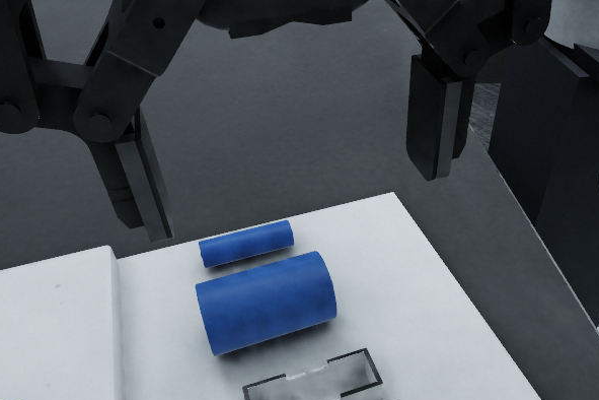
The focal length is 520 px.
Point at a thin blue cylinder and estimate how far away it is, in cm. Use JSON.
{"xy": [237, 243], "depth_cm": 27.5}
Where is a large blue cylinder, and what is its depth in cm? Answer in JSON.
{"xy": [244, 305], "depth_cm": 22.2}
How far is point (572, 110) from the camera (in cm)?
47.5
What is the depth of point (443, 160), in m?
0.17
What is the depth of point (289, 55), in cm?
50.2
